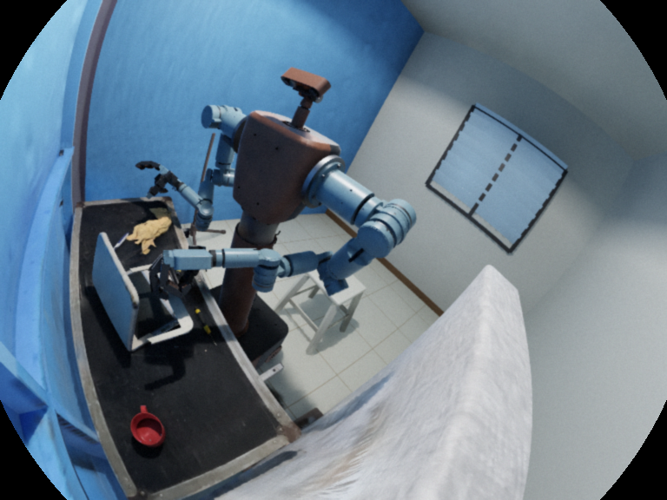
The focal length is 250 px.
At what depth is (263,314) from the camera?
4.336ft

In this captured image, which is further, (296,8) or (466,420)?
(296,8)

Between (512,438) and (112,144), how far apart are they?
211.7 cm

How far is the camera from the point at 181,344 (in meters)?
0.569

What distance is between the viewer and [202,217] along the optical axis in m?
0.853

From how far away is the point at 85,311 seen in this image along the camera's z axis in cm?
45.0

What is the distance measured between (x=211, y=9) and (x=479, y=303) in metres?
1.993

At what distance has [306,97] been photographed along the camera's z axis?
0.624 metres

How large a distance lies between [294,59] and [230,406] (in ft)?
7.070

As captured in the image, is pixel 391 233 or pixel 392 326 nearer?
pixel 391 233

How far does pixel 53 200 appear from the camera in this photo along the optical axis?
36.3cm

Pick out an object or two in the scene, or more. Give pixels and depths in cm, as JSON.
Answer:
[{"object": "yellow rag", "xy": [164, 217], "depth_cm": 88.3}, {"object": "red cup", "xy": [153, 429], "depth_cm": 35.8}]

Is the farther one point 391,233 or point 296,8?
point 296,8

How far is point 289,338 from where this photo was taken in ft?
5.258

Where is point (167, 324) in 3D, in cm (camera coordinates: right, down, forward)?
(-46.5, 20.8, 57.8)

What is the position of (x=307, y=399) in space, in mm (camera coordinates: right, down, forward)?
(-155, 878, 1293)

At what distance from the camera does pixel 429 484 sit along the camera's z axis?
0.499 ft

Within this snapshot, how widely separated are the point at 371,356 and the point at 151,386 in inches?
62.90
